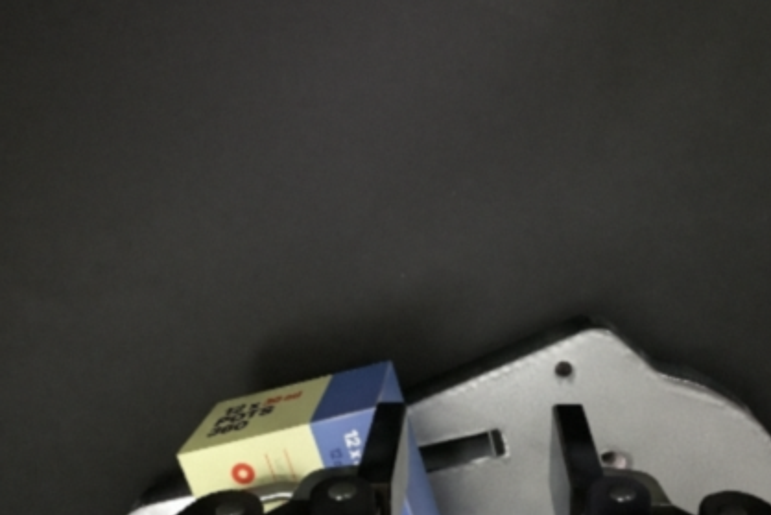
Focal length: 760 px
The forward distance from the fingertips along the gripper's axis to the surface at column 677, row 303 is 5 inches.
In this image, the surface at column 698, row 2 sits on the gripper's right.
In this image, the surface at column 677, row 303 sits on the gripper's right.
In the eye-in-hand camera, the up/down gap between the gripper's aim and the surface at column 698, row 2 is 4 inches up.
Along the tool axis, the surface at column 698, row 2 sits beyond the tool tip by 5 inches.
